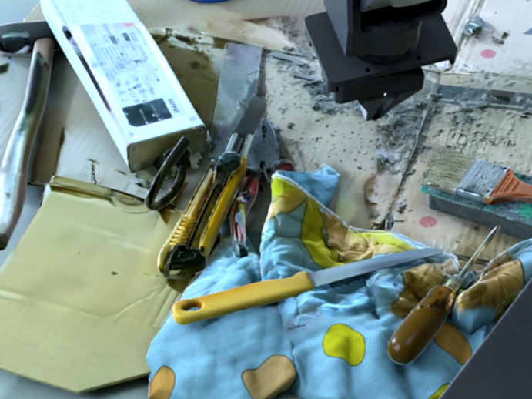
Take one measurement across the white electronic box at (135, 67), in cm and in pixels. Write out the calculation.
True span: about 6.8 cm
Opposite edges: (88, 94), (162, 53)
Apparent span = sqrt((162 - 88)^2 + (94 - 53)^2) = 85 px
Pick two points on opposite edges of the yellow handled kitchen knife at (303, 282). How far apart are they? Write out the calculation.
True span: about 19.2 cm
Opposite edges: (173, 315), (438, 248)
Apparent span = sqrt((438 - 173)^2 + (315 - 248)^2) = 273 px
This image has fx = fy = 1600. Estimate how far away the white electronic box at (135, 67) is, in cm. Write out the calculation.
Depth = focal length * true span / apparent span = 1600 * 6.8 / 85 = 128.0 cm
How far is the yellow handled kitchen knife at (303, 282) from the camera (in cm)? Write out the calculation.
Depth = focal length * true span / apparent span = 1600 * 19.2 / 273 = 112.5 cm
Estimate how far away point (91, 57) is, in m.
1.291
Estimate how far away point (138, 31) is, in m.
1.321
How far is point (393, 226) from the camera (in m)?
1.199
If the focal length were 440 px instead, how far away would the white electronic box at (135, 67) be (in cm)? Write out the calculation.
Depth = focal length * true span / apparent span = 440 * 6.8 / 85 = 35.2 cm
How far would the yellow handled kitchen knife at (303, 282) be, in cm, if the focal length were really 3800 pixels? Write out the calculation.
Depth = focal length * true span / apparent span = 3800 * 19.2 / 273 = 267.3 cm
